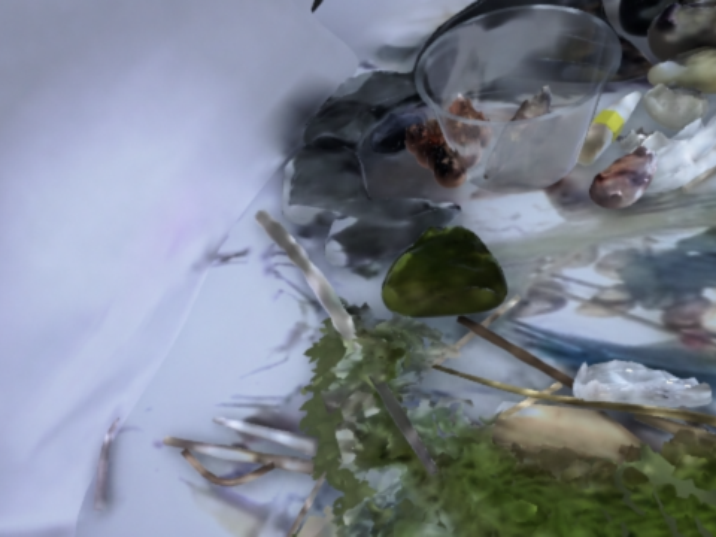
[request] What distance separates the pebble seen at (603, 190) from the camera?
[reply] Estimated at 29.7 cm.
[request] What's the z-distance of the dark grey slate seen at (375, 100) from the camera?
[reply] It's 40.1 cm away.
[request] What is the distance between the camera and point (612, 430)?
[reply] 22.7 cm, roughly.
[request] Tell me which of point (648, 524) and point (403, 275) is more distant from the lens.
[reply] The farther one is point (403, 275).
[request] Ranking the twig seen at (303, 443) and point (485, 427) by distance from the camera, which comes out farther?
[reply] Probably the twig seen at (303, 443).
[request] Of point (704, 176) and point (670, 394), is the latter farther from the camera? Answer yes or no.
[reply] No
